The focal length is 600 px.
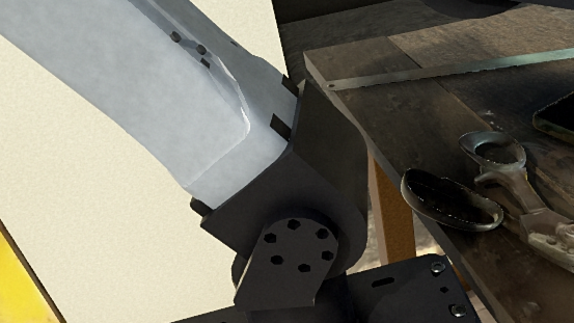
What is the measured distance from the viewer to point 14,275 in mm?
858

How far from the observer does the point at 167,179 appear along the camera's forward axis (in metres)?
0.834

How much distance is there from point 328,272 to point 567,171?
0.884 ft

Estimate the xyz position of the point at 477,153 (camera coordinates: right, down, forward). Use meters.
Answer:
(0.166, -0.007, 0.500)

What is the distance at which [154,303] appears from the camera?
942mm

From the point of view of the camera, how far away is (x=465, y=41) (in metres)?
0.693

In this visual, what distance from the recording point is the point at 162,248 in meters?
0.892

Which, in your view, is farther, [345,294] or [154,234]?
[154,234]

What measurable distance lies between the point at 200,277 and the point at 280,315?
0.643 metres

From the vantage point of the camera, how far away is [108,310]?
3.049 feet

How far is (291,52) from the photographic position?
1.711m

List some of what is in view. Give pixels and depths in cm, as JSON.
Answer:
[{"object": "silver metal ruler", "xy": [339, 84], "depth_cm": 64.6}]

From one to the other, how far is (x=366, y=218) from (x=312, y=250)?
0.095 ft

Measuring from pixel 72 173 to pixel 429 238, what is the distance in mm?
546

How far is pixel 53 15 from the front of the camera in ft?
0.787

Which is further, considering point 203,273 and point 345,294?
point 203,273

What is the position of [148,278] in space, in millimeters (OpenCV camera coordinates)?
(-201, 177, 915)
